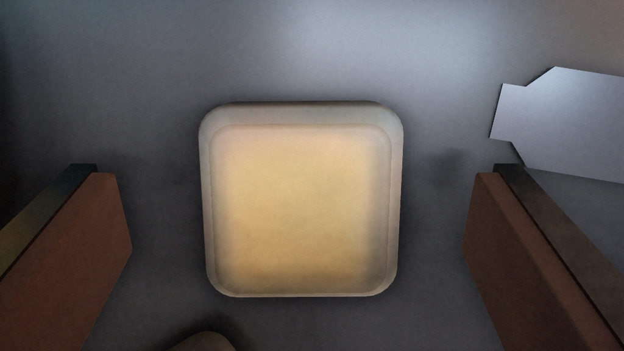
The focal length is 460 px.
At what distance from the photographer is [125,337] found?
96 millimetres

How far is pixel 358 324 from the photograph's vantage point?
0.095 m

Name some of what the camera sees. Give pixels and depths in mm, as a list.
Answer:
- grey slot cover bracket [546, 116]: 83 mm
- cream rounded block [335, 163]: 73 mm

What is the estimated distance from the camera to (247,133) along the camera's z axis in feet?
0.234

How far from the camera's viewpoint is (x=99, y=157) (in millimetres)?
87

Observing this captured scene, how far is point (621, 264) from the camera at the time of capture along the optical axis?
9.2 centimetres

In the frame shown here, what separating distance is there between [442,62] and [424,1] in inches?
0.43

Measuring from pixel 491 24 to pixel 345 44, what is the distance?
26 millimetres

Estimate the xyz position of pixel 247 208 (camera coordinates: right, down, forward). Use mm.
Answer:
(-10, 5, 74)

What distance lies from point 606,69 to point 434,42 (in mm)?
31

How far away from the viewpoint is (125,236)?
0.073 metres

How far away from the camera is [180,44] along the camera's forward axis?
0.268ft

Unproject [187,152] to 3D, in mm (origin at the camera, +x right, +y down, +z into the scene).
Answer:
(-23, -4, 86)

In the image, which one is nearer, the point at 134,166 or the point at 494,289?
the point at 494,289

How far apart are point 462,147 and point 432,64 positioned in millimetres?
16

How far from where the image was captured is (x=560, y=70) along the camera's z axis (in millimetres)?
81
